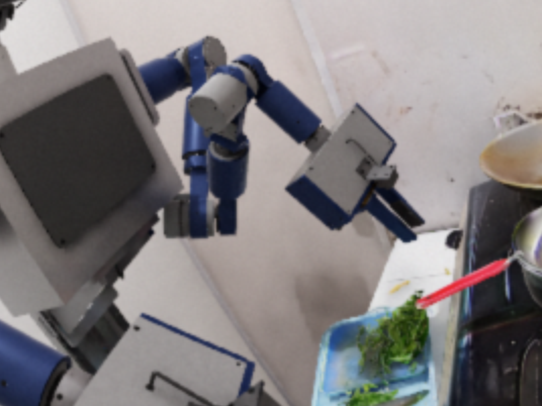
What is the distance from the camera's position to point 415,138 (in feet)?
3.016

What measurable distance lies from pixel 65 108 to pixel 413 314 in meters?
0.602

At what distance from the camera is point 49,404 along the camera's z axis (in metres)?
0.209

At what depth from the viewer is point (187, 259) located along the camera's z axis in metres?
1.485

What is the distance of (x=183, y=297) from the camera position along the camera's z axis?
1.431 m

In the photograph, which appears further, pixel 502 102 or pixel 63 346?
pixel 502 102

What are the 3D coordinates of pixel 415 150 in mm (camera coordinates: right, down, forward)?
(297, -116, 932)

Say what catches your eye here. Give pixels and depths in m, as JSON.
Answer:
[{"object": "metal wok", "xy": [526, 162], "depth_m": 0.744}]

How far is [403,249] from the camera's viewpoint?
3.259 ft

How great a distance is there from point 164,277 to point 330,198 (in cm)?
95.9

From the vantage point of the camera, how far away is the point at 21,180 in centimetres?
49.4

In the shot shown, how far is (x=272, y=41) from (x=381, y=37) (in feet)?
0.941

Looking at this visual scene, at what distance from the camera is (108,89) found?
0.626m

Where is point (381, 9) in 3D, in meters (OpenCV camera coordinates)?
(0.188, -0.382, 0.827)

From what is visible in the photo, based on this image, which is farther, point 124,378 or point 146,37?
point 146,37

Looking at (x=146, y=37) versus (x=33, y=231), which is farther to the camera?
(x=146, y=37)

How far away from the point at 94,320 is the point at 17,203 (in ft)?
1.153

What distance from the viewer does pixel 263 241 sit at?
1348 mm
